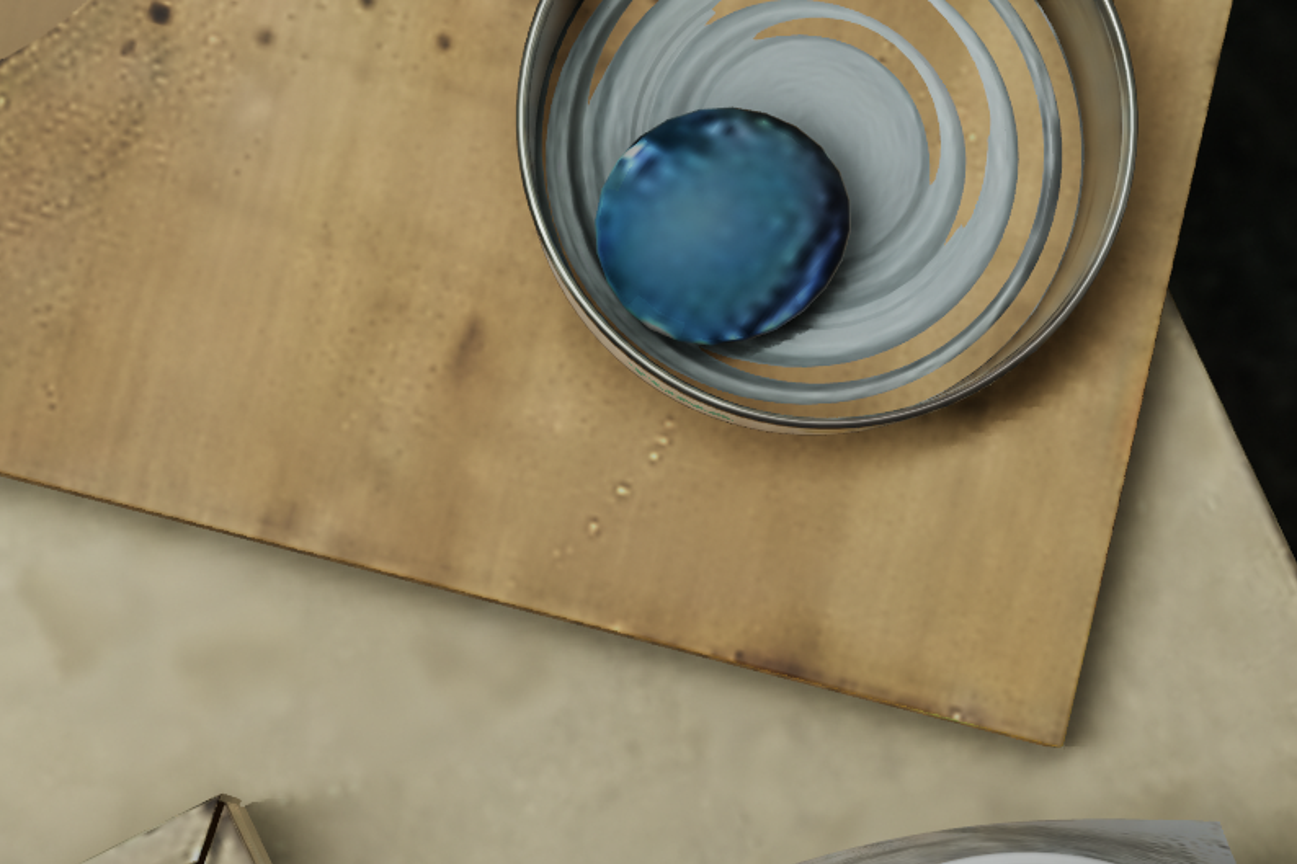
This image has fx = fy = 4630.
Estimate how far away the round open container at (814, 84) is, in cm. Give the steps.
Real span ≈ 8.7 cm
Edges: (532, 218), (1122, 218)
Apparent span = 1122 - 532 = 590 px
Depth = focal length · real span / apparent span = 4630 · 8.7 / 590 = 68.3 cm
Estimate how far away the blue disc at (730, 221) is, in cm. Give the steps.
Real span ≈ 3.7 cm
Edges: (601, 265), (844, 184)
Apparent span = √((844 - 601)² + (265 - 184)²) = 256 px
Depth = focal length · real span / apparent span = 4630 · 3.7 / 256 = 66.9 cm
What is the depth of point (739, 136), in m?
0.663
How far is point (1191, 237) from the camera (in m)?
1.619
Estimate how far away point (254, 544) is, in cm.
69.5
